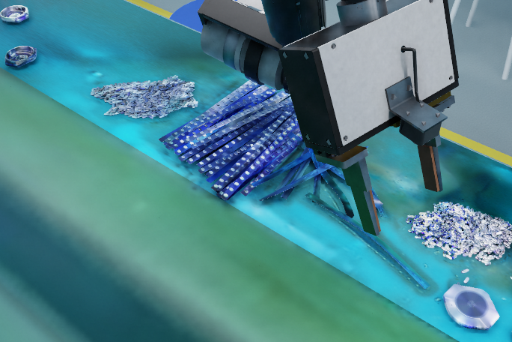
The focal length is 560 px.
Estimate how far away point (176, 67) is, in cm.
90.7
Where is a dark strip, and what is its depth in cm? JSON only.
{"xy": [348, 211], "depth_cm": 68.1}
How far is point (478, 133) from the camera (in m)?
1.932
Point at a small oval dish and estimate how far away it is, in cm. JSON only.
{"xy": [22, 52], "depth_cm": 93.8}
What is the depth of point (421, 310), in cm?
58.7
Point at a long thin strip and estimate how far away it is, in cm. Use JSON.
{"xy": [418, 279], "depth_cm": 61.0}
